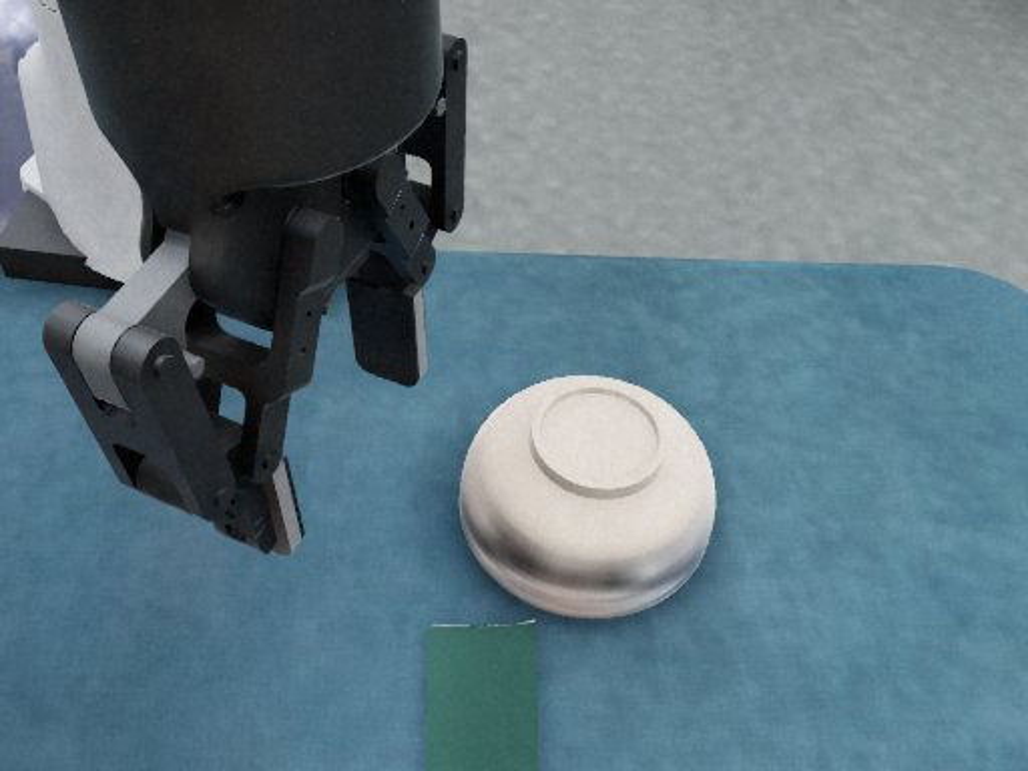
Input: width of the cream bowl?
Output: Around 110 mm, I'd say.
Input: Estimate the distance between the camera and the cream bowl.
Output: 482 mm, roughly.
